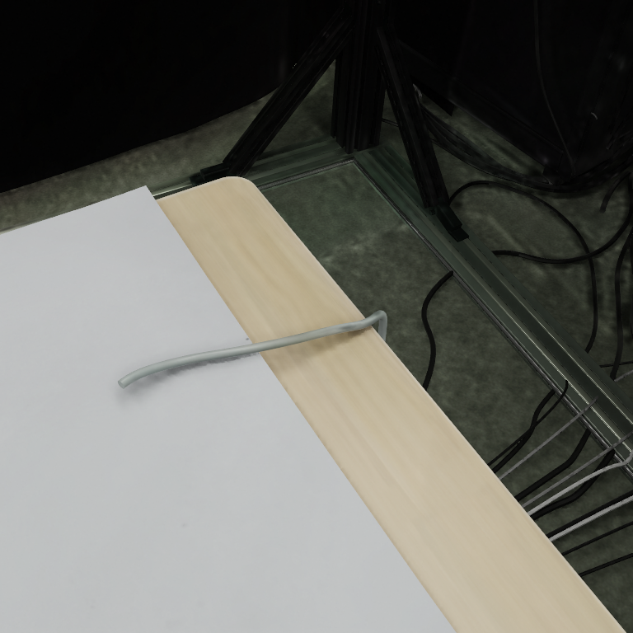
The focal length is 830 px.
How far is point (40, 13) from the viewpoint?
1.49m

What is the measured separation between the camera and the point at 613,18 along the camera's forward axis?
57.46 inches

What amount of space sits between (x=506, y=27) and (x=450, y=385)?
2.512ft

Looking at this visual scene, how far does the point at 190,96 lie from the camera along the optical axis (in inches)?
71.00

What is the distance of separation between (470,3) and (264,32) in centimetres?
44.7

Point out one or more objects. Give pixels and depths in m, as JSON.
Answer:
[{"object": "grey cord", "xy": [126, 382], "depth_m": 0.587}]

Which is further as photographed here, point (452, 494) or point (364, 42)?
point (364, 42)

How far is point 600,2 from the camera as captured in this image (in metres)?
1.48

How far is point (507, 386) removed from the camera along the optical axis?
142.6 cm

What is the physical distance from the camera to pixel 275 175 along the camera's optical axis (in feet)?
5.73

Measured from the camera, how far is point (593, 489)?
51.16 inches

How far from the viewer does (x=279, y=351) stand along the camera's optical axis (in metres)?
0.66

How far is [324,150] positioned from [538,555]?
1364 mm

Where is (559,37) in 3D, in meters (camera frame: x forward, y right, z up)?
(1.586, 0.465, 0.534)

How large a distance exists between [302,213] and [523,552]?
1.21 metres

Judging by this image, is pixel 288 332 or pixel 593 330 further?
pixel 593 330

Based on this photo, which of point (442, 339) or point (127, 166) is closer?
point (442, 339)

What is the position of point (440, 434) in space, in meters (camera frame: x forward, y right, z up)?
(0.617, 0.092, -0.088)
